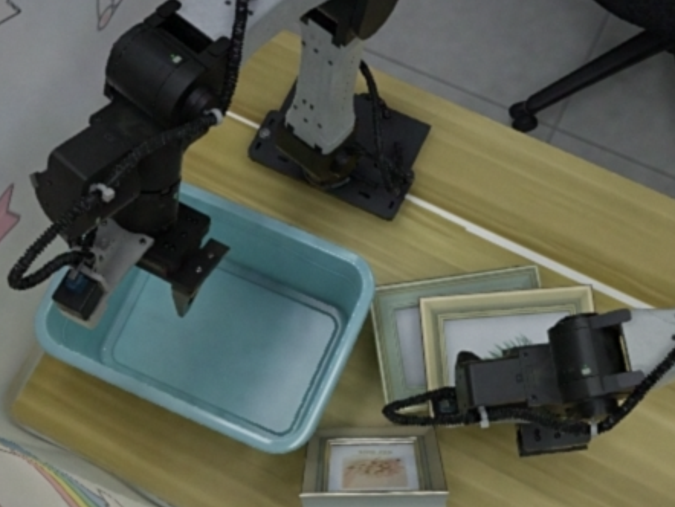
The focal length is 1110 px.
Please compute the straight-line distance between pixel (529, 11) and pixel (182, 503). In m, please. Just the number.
1.38
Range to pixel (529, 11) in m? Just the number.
2.25
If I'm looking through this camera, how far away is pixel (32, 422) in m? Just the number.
1.29
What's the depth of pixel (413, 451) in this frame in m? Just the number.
1.22
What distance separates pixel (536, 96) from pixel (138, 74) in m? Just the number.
1.39
